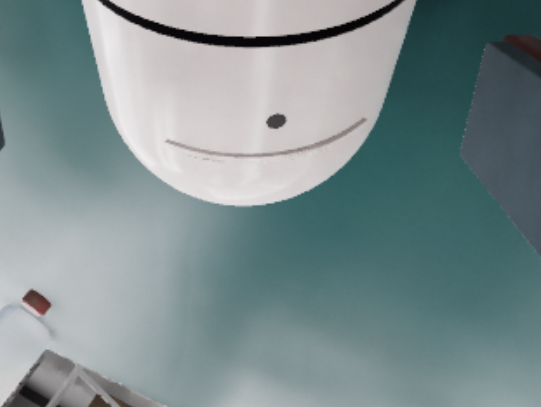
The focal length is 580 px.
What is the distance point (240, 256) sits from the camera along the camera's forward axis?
11.14 inches

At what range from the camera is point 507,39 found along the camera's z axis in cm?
9.2

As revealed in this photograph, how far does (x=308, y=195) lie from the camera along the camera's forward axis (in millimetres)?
219

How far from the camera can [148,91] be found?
0.332ft

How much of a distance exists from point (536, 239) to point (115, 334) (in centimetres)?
49.8

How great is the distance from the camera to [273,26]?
8.5 cm

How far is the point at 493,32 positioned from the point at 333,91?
0.189 ft

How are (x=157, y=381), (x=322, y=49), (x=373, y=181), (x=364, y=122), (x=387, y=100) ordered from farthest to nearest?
(x=157, y=381), (x=373, y=181), (x=387, y=100), (x=364, y=122), (x=322, y=49)

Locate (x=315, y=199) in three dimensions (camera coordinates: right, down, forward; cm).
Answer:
(1.7, -0.2, 21.8)

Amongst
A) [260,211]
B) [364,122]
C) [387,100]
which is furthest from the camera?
[260,211]

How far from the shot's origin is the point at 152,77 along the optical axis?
3.85 inches

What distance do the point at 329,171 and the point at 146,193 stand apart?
0.17 meters

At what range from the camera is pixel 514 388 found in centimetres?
25.3

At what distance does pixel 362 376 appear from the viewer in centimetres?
31.9

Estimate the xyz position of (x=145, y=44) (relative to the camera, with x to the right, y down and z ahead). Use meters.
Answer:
(-0.020, -0.026, 0.092)

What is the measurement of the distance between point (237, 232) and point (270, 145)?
162 mm

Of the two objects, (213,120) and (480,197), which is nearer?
(213,120)

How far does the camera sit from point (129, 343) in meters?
0.52

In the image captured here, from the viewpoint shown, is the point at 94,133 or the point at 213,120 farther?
the point at 94,133

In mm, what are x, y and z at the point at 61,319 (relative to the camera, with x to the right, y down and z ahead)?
(-222, 123, 594)

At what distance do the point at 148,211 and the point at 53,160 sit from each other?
6.4 centimetres

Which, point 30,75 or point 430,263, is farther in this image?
point 30,75
